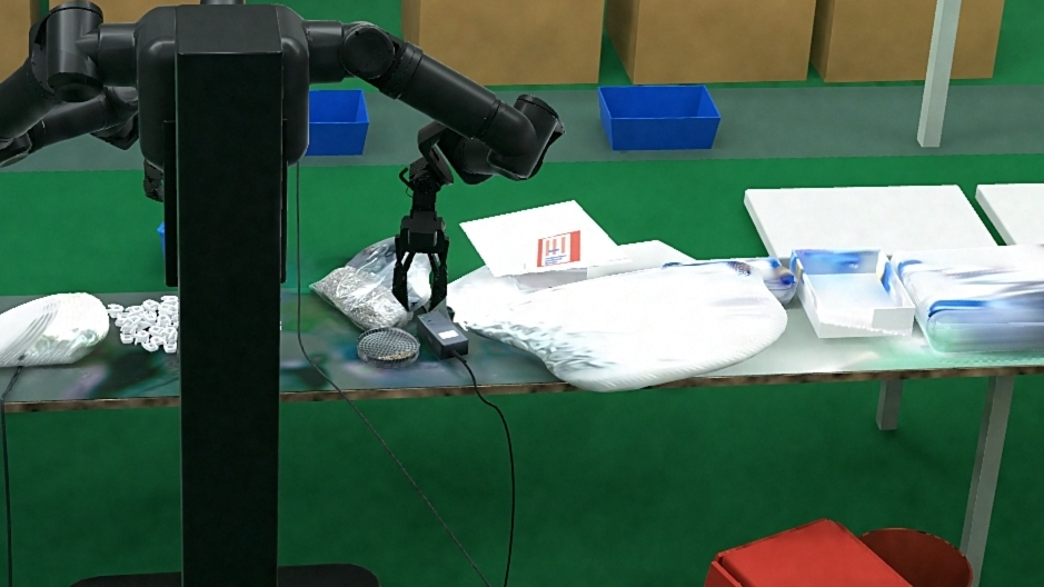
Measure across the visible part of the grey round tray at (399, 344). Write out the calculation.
Physical size ≈ 11.0 cm
Edge pixels: (357, 347), (419, 347)
Apparent size = 419 − 357 = 62 px
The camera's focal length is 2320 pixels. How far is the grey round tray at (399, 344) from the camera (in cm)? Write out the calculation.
Distance = focal length × physical size / apparent size = 2320 × 11.0 / 62 = 411.6 cm
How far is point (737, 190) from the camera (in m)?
4.82
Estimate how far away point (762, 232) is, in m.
4.63
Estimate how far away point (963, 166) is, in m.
5.00
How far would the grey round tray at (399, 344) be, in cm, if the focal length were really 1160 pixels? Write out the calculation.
Distance = focal length × physical size / apparent size = 1160 × 11.0 / 62 = 205.8 cm
